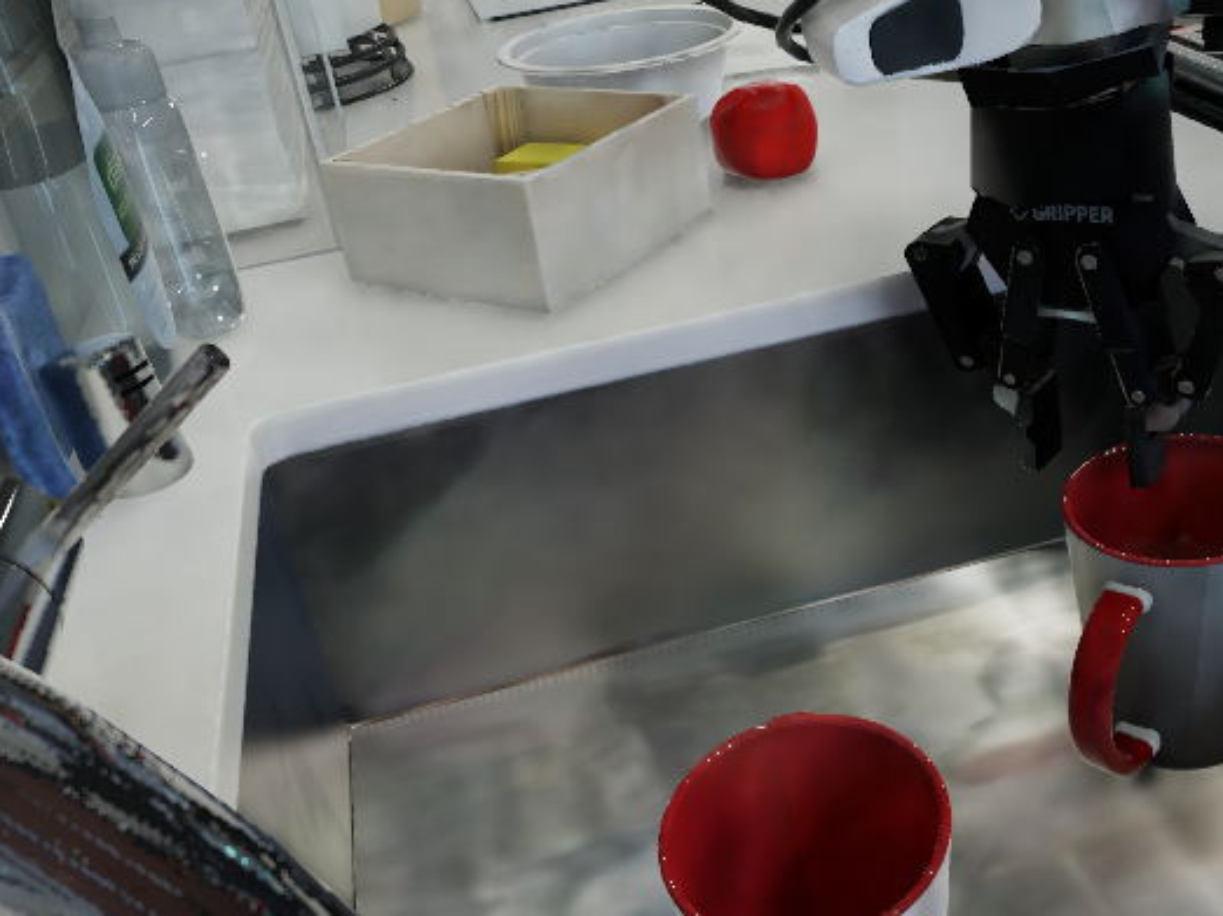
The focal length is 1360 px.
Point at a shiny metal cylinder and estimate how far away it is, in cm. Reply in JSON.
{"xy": [10, 528], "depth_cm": 33.8}
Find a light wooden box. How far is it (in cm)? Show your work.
Position in the image: (631, 200)
Endpoints: (325, 190), (711, 206)
Apparent span = sqrt((711 - 325)^2 + (206 - 190)^2) = 386 px
Actual span: about 19.0 cm
Distance from the camera = focal length * actual span / apparent span = 1360 * 19.0 / 386 = 66.9 cm
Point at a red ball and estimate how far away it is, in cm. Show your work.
Position in the image: (760, 141)
Endpoints: (710, 130), (817, 130)
Apparent span = 817 - 710 = 107 px
Actual span: about 5.8 cm
Distance from the camera = focal length * actual span / apparent span = 1360 * 5.8 / 107 = 73.7 cm
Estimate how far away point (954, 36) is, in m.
0.44
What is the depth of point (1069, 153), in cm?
46.5
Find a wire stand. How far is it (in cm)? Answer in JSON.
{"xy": [369, 52], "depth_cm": 101.9}
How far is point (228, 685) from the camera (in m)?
0.41
